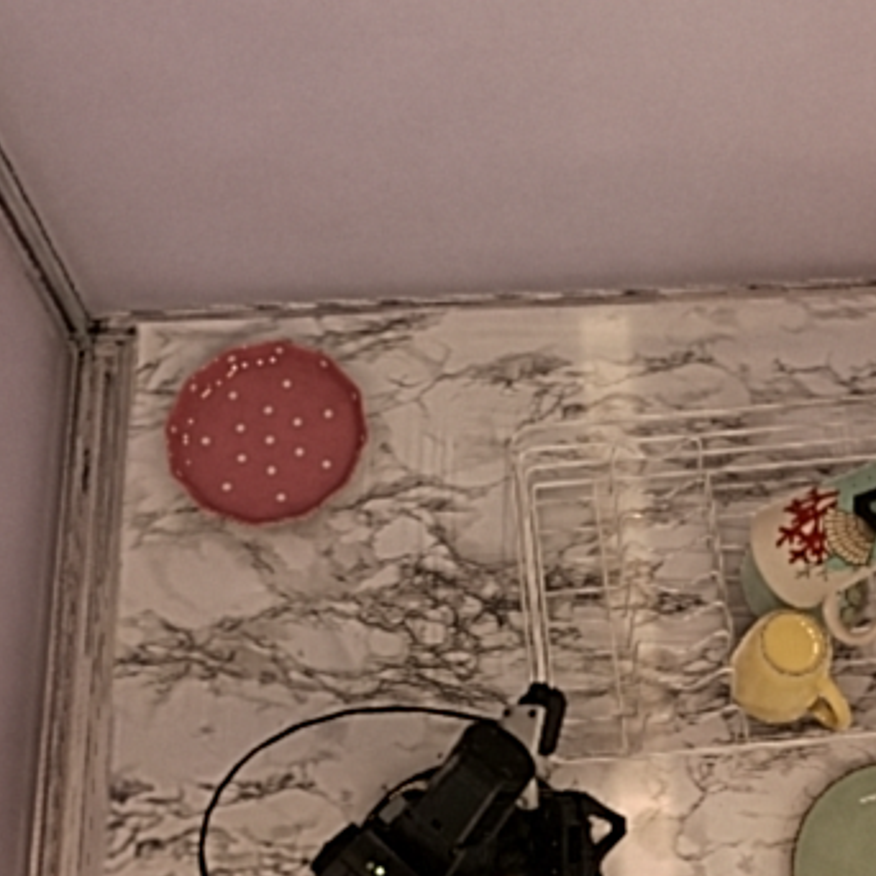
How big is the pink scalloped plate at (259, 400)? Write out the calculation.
Physical size ≈ 19.3 cm
Edges: (166, 450), (365, 417)
Size in pixels = √((365 - 166)² + (450 - 417)²) = 202 px
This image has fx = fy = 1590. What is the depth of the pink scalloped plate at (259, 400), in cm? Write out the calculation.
Depth = focal length · physical size / size in pixels = 1590 · 19.3 / 202 = 151.9 cm
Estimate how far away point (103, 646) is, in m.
1.512
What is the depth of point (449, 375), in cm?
158.5
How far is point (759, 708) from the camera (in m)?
1.383
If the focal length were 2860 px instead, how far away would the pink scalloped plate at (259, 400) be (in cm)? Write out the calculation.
Depth = focal length · physical size / size in pixels = 2860 · 19.3 / 202 = 273.3 cm
